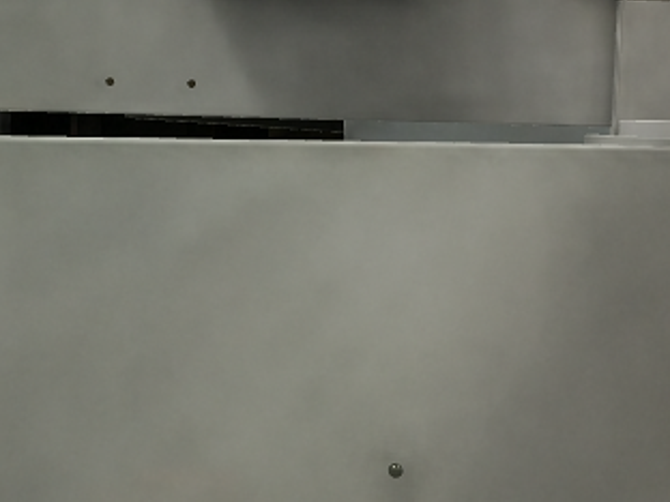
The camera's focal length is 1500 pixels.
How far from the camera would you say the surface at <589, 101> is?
58.7 cm.

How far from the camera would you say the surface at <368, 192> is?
31.6 cm.

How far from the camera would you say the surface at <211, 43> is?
57.5 cm.

